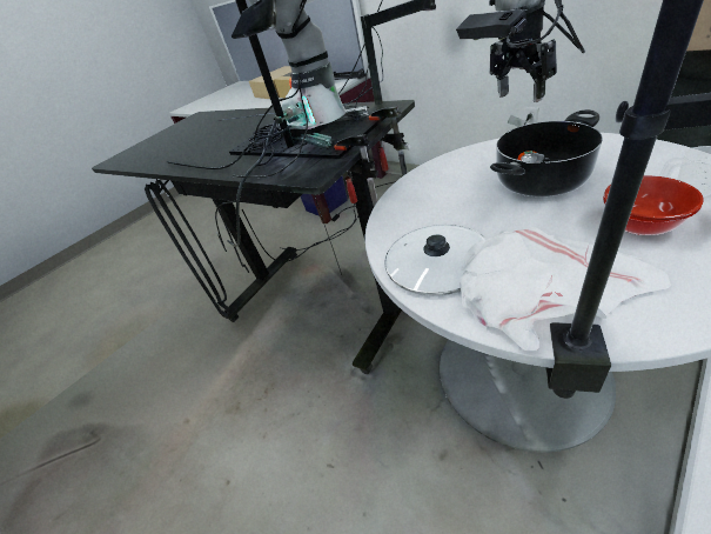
[request] Depth estimate for the red bowl @ column 650, row 225, please.
[reply] Approx. 0.706 metres.
[request] How far from the camera would you say the clear measuring cup @ column 709, row 167 is?
[reply] Approx. 0.754 metres.
[request] If you measured straight from the white towel @ column 541, row 278 to the black pot @ column 587, row 142 with a ruler, what would you get?
[reply] Approx. 0.528 metres.
[request] Any idea how far the clear measuring cup @ column 709, row 167 is from the clear glass lid @ column 423, row 253?
[reply] Approx. 0.615 metres.
[request] From the camera's viewpoint, is the clear glass lid @ column 423, row 253 closer in than the black pot @ column 587, row 142?
[reply] Yes.
